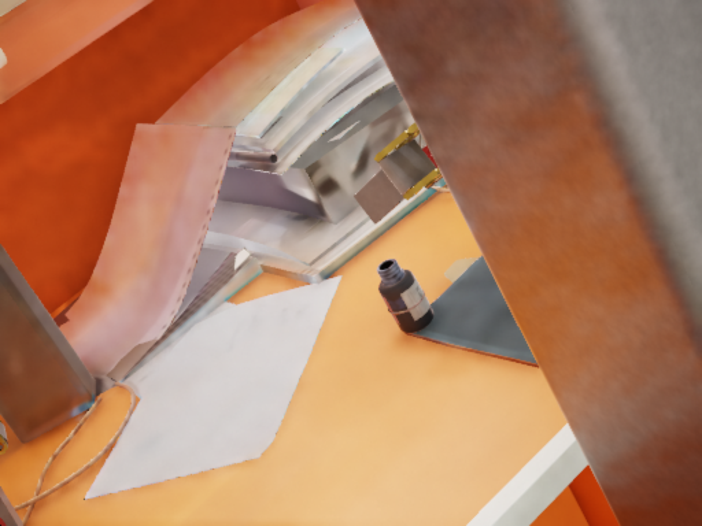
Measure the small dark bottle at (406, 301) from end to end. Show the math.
True span: about 5.2 cm
Edges: (382, 261), (422, 328)
Span in the image = sqrt((422 - 382)^2 + (328 - 261)^2) = 78 px
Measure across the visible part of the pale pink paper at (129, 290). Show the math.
True span: about 23.6 cm
Edges: (96, 381), (192, 126)
Span in the image = sqrt((192 - 96)^2 + (381 - 126)^2) = 272 px
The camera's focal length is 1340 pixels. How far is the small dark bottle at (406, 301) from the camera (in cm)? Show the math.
Depth = focal length * true span / span in the image = 1340 * 5.2 / 78 = 89.3 cm
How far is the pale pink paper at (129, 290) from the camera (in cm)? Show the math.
Depth = focal length * true span / span in the image = 1340 * 23.6 / 272 = 116.3 cm
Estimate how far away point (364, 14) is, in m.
0.506
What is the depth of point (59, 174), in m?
1.256
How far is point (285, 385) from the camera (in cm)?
92.1
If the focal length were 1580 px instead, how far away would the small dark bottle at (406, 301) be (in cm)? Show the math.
Depth = focal length * true span / span in the image = 1580 * 5.2 / 78 = 105.3 cm
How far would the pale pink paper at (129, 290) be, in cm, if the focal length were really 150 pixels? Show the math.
Depth = focal length * true span / span in the image = 150 * 23.6 / 272 = 13.0 cm
